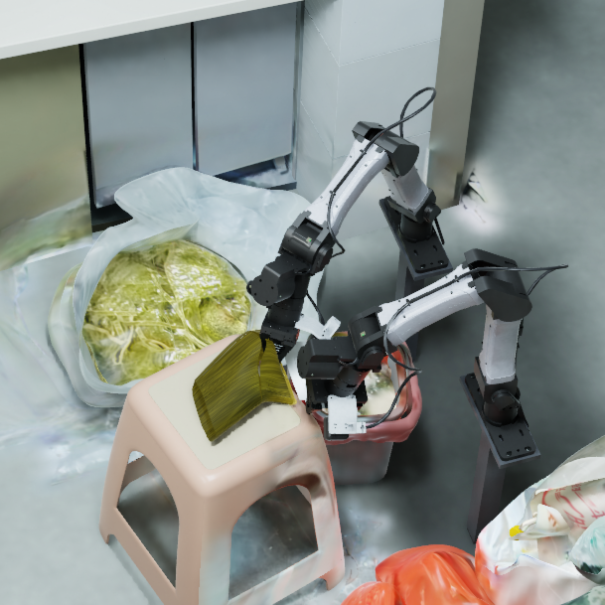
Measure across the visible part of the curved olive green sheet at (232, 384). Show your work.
Real span ~ 16.8 cm
Edge pixels: (194, 402), (279, 363)
Span in the image = sqrt((279 - 194)**2 + (402 - 363)**2) = 94 px
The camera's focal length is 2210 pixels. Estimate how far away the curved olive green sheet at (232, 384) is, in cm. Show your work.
Depth = focal length * real span / span in the image = 2210 * 16.8 / 94 = 395.0 cm
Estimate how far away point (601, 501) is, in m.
4.06
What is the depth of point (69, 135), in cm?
454.6
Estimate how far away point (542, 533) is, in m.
4.03
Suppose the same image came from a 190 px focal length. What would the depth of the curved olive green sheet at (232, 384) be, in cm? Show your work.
Depth = focal length * real span / span in the image = 190 * 16.8 / 94 = 34.0 cm
